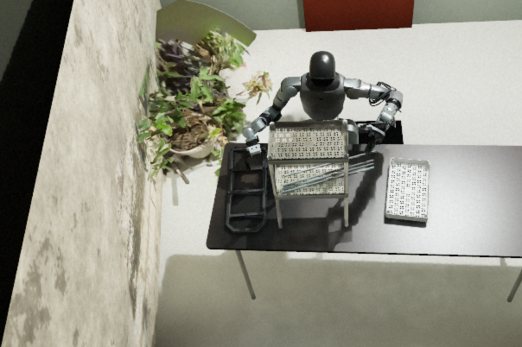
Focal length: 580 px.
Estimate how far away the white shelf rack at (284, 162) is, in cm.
220.8
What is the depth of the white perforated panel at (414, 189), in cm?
257.5
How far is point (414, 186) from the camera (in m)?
2.62
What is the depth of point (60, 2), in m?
2.98
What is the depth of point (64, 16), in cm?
302.3
